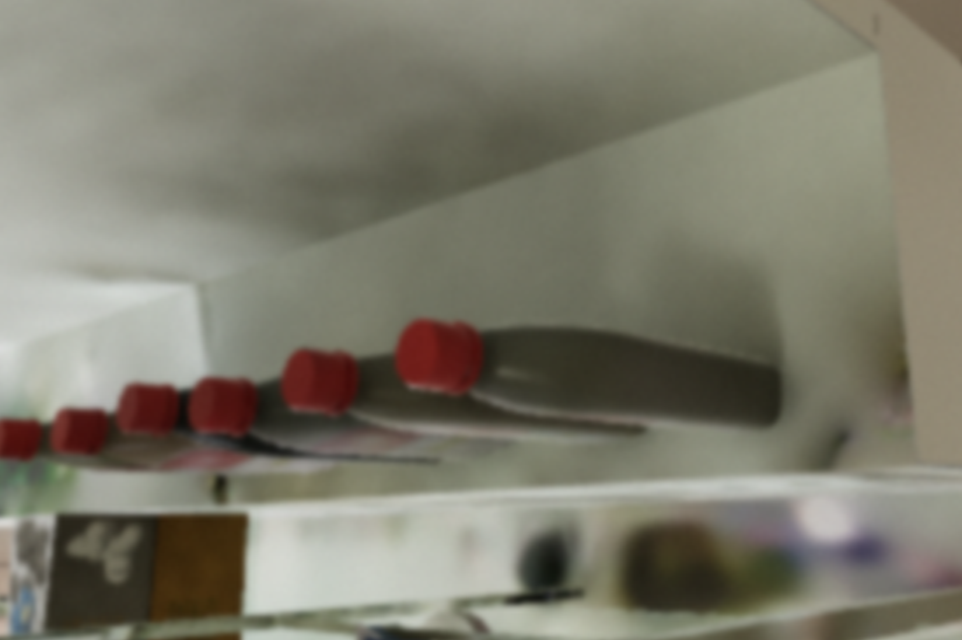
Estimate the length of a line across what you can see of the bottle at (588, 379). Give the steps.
Physical span ~ 5.5 cm
Edges: (585, 419), (594, 325)
Span in pixels = sqrt((594 - 585)**2 + (419 - 325)**2) = 94 px
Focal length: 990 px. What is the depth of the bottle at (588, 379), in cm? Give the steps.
Distance from the camera = focal length * physical span / span in pixels = 990 * 5.5 / 94 = 57.9 cm
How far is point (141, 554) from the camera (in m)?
1.148
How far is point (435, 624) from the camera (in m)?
1.349
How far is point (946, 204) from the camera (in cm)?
75.3
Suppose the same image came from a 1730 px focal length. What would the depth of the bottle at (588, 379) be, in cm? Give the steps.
Distance from the camera = focal length * physical span / span in pixels = 1730 * 5.5 / 94 = 101.2 cm
